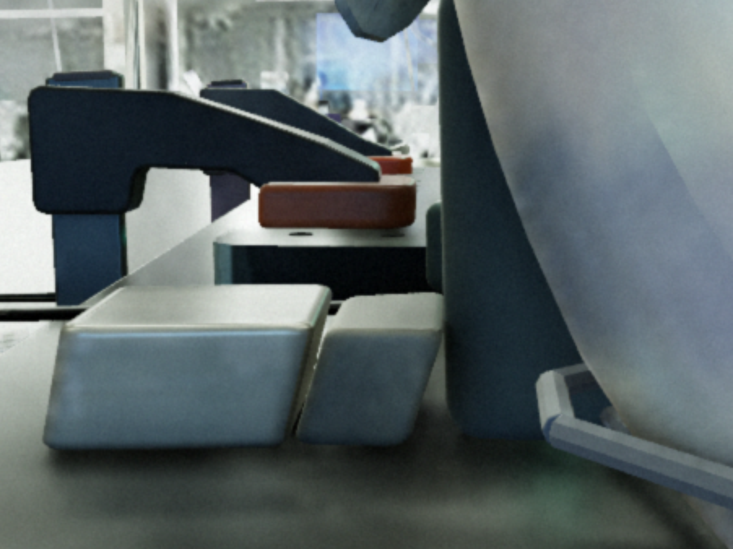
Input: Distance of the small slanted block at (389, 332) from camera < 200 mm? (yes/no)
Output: Yes
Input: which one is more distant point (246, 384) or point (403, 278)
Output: Point (403, 278)
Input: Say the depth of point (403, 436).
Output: ~129 mm
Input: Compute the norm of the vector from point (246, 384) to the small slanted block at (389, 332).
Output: ~19 mm
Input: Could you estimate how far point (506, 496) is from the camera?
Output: ~114 mm
